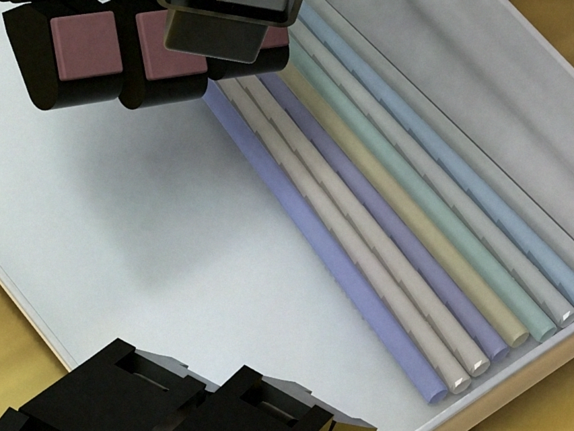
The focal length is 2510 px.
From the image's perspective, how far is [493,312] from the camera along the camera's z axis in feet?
2.701

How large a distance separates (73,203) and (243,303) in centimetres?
7.1

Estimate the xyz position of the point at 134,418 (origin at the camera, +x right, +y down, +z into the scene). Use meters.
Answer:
(-0.039, 0.052, 0.644)

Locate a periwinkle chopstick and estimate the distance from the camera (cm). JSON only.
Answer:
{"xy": [407, 360], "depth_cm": 81.5}

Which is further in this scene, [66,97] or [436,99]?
[436,99]

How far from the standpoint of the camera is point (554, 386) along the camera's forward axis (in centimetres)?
82.0

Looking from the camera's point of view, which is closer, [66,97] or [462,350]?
[66,97]

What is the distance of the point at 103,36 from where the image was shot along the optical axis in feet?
2.459

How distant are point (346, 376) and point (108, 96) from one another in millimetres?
132

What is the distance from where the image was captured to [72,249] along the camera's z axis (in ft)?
2.781

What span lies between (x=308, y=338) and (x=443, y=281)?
4.8 centimetres

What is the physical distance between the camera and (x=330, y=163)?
85.7cm

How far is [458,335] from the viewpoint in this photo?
0.818 m

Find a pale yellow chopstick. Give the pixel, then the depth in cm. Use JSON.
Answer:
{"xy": [477, 289], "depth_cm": 82.8}

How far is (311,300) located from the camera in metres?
0.836

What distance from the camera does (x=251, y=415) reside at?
65.1cm

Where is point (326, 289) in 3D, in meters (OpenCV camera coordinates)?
(0.013, 0.025, 0.838)

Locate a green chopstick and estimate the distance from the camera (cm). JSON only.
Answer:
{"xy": [468, 248], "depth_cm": 83.6}

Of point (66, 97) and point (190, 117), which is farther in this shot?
point (190, 117)

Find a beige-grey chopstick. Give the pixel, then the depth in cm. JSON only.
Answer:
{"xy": [435, 310], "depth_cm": 82.3}

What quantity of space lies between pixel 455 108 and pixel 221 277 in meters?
0.105
